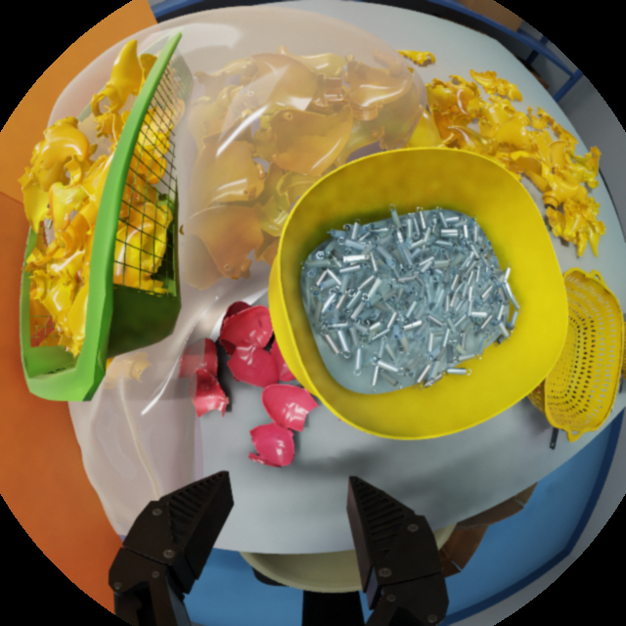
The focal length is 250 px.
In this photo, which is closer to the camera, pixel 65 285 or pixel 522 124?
pixel 65 285

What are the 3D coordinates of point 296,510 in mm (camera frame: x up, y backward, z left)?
(-204, -201, 17)

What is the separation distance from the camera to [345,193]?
0.466ft

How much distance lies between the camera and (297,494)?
203 millimetres

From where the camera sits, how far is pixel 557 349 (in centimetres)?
11.3

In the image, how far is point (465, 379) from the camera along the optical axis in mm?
153

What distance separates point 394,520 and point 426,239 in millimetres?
186

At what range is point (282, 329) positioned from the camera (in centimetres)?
12.9

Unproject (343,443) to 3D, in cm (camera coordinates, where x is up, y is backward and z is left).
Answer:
(-12.1, -20.8, -2.9)

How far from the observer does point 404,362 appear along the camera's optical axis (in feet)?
0.59

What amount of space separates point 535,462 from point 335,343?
350mm

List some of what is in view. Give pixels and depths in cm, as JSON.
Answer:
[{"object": "small metal cylinders", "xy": [391, 309], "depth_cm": 17.3}, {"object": "green basket", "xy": [147, 316], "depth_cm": 11.0}, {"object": "red shell fragment", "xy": [217, 397], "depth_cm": 20.9}, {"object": "yellow mesh basket", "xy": [593, 282], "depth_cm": 14.8}]

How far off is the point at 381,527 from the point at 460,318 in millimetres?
160

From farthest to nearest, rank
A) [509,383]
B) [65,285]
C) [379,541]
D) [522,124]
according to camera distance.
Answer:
[522,124], [65,285], [509,383], [379,541]

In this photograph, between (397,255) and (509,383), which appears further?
(397,255)

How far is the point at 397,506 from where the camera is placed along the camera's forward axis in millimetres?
88

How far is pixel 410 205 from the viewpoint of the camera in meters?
0.18

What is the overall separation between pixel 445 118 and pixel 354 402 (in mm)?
345
